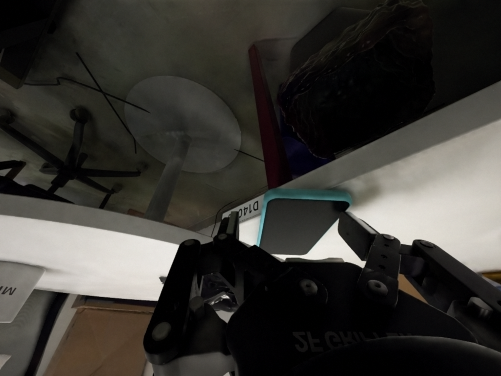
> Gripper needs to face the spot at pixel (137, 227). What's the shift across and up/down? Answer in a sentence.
To face the spot at pixel (137, 227) head-on, the hand should translate 179 mm to the left and 45 mm down.
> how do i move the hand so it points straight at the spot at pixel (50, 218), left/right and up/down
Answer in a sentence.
To line the gripper up with the spot at pixel (50, 218), it should move 259 mm to the left and 19 mm down.
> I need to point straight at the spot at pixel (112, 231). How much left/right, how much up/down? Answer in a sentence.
The alignment correction needed for the spot at pixel (112, 231) in the tool frame is 201 mm to the left and 43 mm down.
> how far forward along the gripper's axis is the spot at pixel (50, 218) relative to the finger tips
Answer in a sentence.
Along where the gripper points, the separation between its tips and the spot at pixel (50, 218) is 32 mm.
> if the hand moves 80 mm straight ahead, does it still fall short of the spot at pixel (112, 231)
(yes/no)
No.
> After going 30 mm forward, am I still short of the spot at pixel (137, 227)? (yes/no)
Yes.
